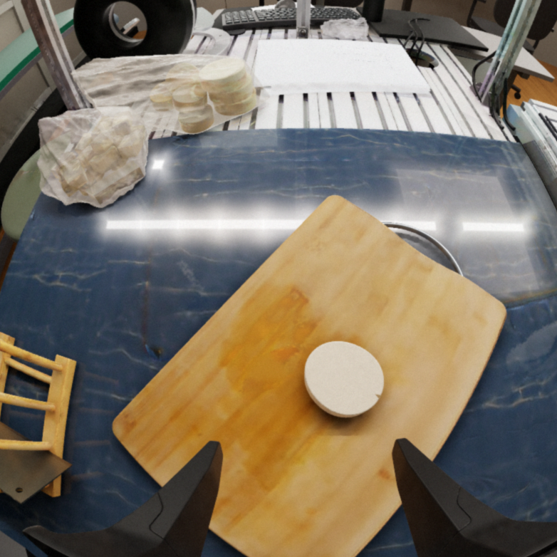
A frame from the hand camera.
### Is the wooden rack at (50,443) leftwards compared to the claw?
Yes.

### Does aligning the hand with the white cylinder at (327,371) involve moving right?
Yes.

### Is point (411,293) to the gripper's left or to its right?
Right.

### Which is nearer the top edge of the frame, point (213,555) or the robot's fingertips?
The robot's fingertips are nearer the top of the frame than point (213,555).

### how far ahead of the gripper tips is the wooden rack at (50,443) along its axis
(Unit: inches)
Roughly 2.4 inches.

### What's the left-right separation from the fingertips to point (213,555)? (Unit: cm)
From here, 7.8 centimetres to the left.

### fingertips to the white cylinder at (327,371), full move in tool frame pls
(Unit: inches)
It's 0.7 inches to the right, 1.8 inches down and 4.7 inches forward in the gripper's frame.

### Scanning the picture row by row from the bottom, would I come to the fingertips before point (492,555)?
No.

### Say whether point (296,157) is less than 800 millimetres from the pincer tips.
Yes.

